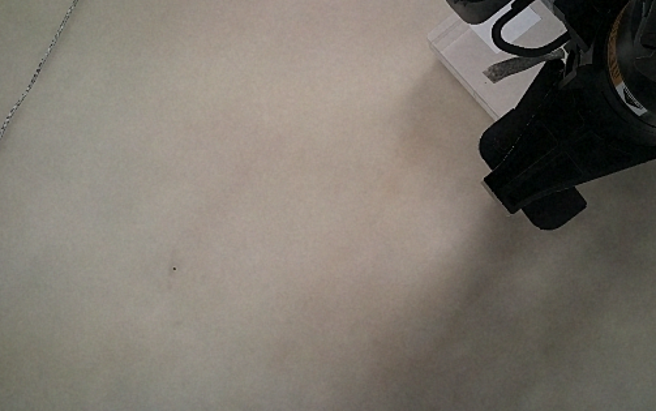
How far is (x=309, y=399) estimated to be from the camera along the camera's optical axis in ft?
1.750

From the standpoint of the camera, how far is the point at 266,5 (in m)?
0.604

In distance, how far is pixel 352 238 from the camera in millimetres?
551

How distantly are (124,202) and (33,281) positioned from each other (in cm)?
7.3

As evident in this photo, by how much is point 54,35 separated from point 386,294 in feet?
0.924

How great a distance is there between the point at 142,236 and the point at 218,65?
0.373 feet

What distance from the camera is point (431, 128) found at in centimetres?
55.6

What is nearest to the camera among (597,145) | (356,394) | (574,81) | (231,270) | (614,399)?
(574,81)

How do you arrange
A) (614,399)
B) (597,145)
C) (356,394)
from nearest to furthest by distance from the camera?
1. (597,145)
2. (614,399)
3. (356,394)

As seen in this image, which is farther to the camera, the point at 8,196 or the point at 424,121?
the point at 8,196

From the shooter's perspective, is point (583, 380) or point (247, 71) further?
point (247, 71)

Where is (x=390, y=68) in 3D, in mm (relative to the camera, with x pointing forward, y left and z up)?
(572, -36, 79)

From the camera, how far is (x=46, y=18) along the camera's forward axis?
25.37 inches

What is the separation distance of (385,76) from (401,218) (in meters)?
0.086

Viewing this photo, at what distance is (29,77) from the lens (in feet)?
2.086

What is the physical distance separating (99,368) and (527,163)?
28.3cm

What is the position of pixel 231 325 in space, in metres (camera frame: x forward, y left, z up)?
(0.556, 0.054, -0.067)

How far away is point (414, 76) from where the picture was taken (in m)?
0.567

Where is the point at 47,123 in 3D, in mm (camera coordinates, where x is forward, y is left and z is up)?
(623, 177, 52)

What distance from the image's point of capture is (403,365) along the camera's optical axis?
1.723ft

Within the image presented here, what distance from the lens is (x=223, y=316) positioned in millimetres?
559

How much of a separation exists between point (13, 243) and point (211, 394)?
163 millimetres

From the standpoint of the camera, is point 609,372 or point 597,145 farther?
point 609,372
